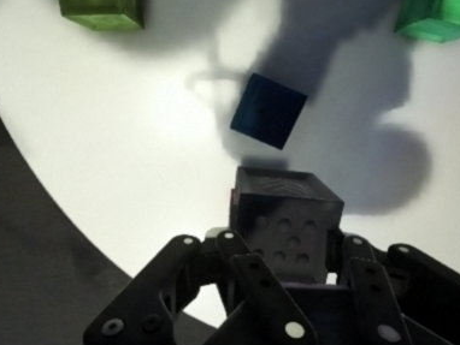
(1) Tell me whether the green block @ [434, 10] is above or below the gripper axis in the wrist view, and how far.
Solution: 14.5 cm up
(2) Am I, at my fingertips, closer than 20 cm to the dark blue block @ [275, 120]? Return a boolean.
Solution: true
(3) If I wanted my jaws lined up with the green block @ [434, 10], how far would I slide sideways?
Solution: 14.1 cm right
